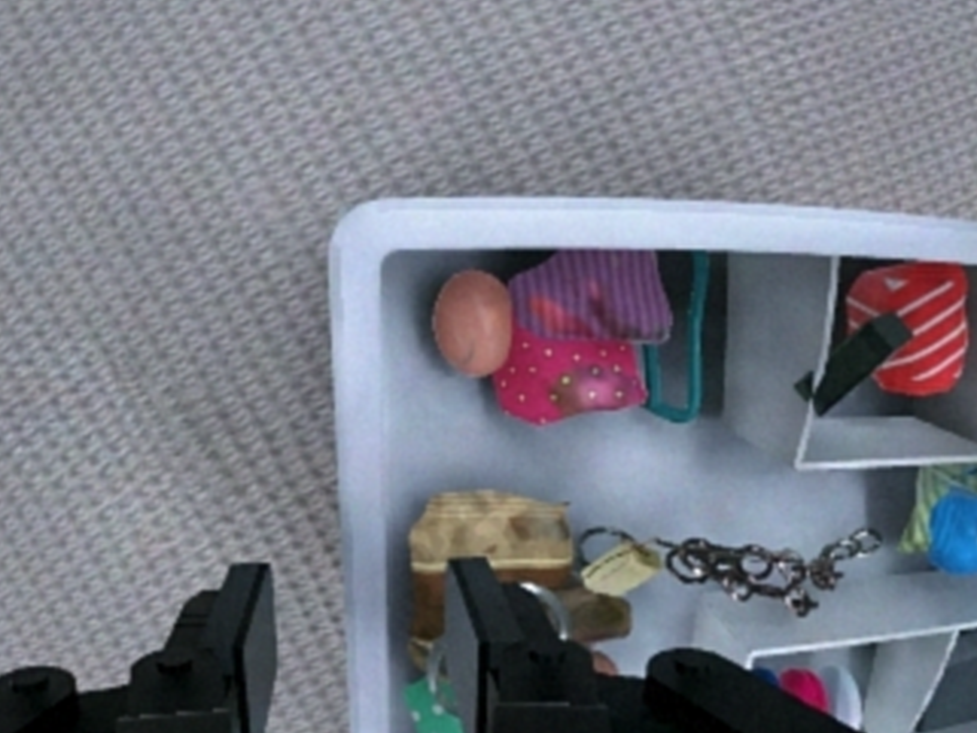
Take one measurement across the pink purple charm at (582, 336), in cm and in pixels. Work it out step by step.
True size ≈ 5.6 cm
Endpoints: (435, 336), (699, 336)
Apparent size = 699 − 435 = 264 px
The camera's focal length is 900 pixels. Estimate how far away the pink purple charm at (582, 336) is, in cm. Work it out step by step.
Depth = focal length × true size ÷ apparent size = 900 × 5.6 ÷ 264 = 19.1 cm
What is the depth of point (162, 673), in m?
0.110
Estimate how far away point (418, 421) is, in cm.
20.0
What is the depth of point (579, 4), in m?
0.349
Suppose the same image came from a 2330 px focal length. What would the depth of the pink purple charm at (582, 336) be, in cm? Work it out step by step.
Depth = focal length × true size ÷ apparent size = 2330 × 5.6 ÷ 264 = 49.4 cm
